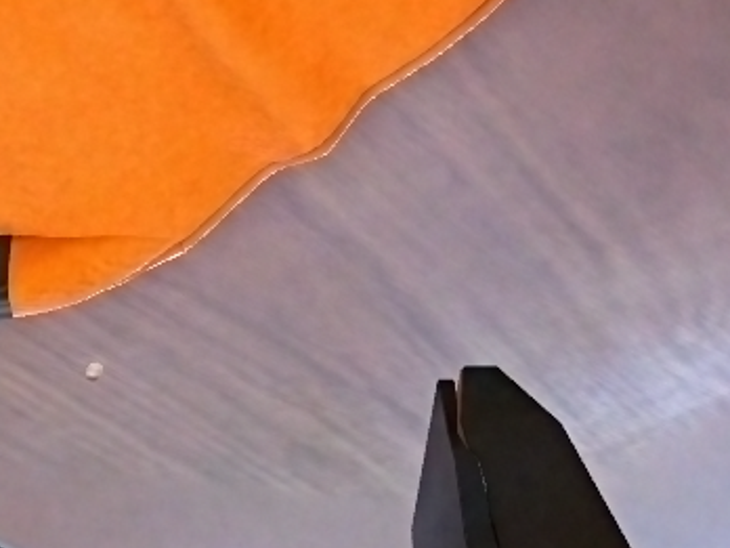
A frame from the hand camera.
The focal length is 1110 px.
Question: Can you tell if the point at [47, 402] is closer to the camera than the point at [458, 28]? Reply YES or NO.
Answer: NO.

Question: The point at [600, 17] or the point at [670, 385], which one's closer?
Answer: The point at [600, 17].

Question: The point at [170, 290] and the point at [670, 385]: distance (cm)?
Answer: 14.5cm.

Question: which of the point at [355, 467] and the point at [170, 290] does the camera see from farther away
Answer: The point at [355, 467].

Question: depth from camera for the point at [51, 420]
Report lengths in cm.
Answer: 27.9cm.

